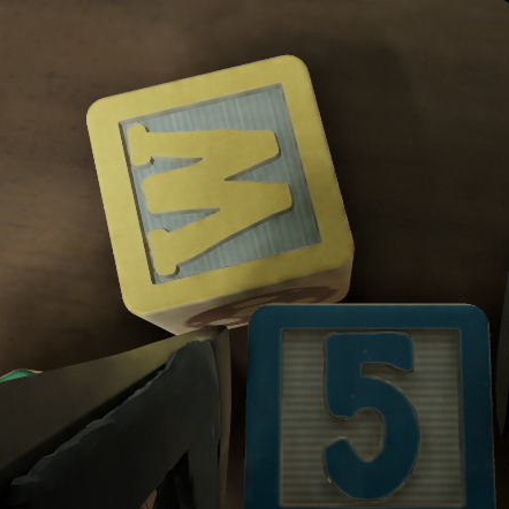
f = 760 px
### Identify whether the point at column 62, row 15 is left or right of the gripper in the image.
Left.

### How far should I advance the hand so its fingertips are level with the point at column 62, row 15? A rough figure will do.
About 5 cm.

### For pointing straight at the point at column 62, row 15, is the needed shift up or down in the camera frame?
Up.

